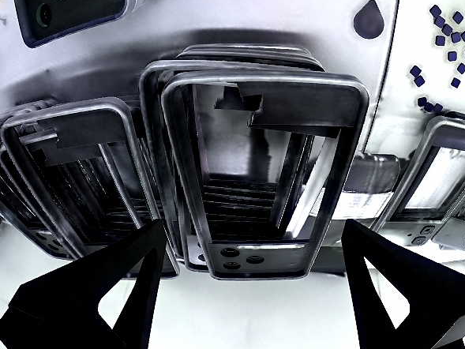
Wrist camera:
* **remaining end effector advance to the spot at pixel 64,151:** 1.9 cm
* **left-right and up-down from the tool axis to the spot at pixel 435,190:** right 19.1 cm, then down 3.8 cm
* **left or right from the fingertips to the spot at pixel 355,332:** right
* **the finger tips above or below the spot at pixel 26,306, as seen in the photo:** above
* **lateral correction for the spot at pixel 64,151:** left 11.0 cm
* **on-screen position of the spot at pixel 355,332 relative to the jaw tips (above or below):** below
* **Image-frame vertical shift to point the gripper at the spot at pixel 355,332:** down
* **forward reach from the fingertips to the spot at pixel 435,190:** 9.2 cm
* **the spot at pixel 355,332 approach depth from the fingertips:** 5.1 cm
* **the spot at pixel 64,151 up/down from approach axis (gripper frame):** up 3.6 cm
